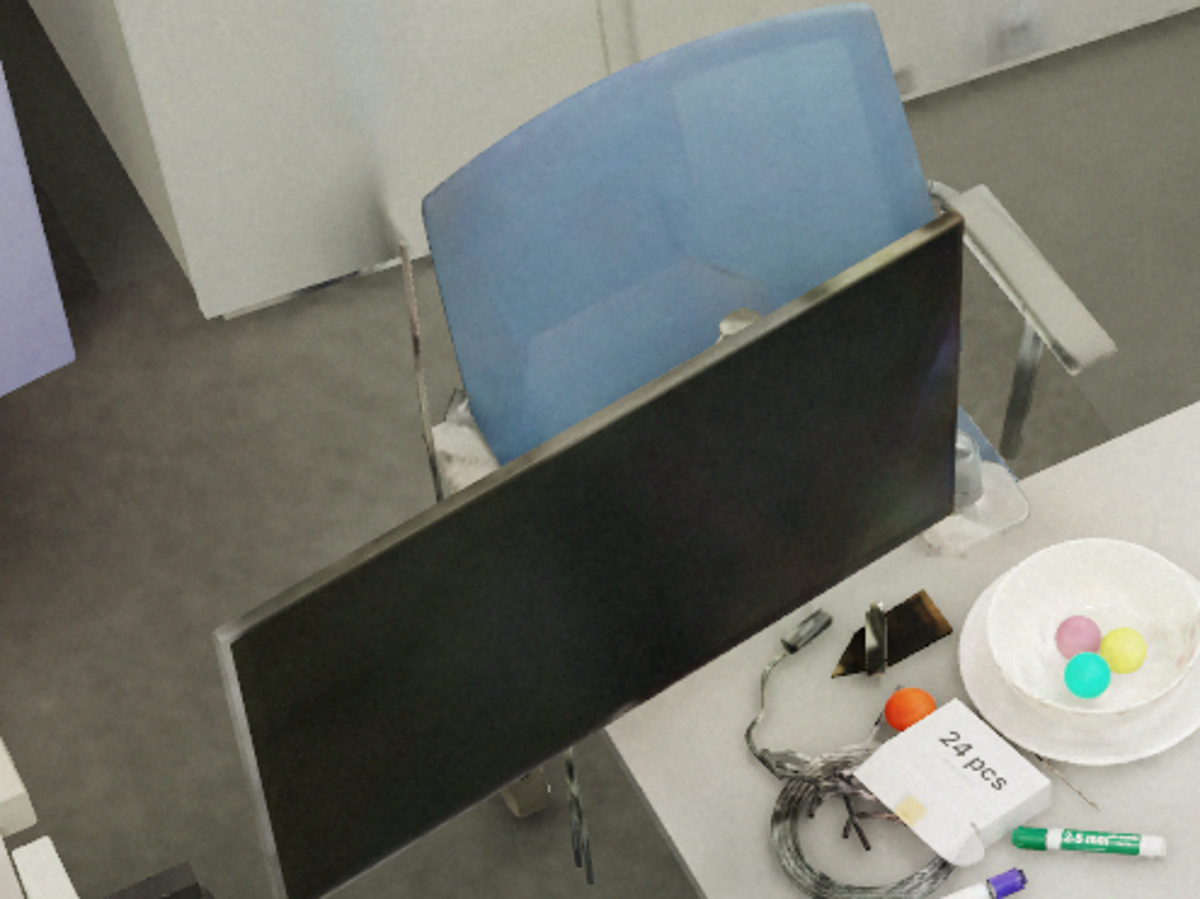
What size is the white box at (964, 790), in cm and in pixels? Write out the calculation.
Real span ≈ 12.2 cm
Edge pixels: (904, 730), (1007, 833)
Apparent span = sqrt((1007 - 904)^2 + (833 - 730)^2) = 146 px
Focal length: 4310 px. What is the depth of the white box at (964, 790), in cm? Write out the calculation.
Distance = focal length * real span / apparent span = 4310 * 12.2 / 146 = 360.2 cm
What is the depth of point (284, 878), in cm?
326.7
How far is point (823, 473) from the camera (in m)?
3.348
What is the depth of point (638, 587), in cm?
329.6
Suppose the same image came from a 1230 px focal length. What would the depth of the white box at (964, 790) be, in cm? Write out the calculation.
Distance = focal length * real span / apparent span = 1230 * 12.2 / 146 = 102.8 cm
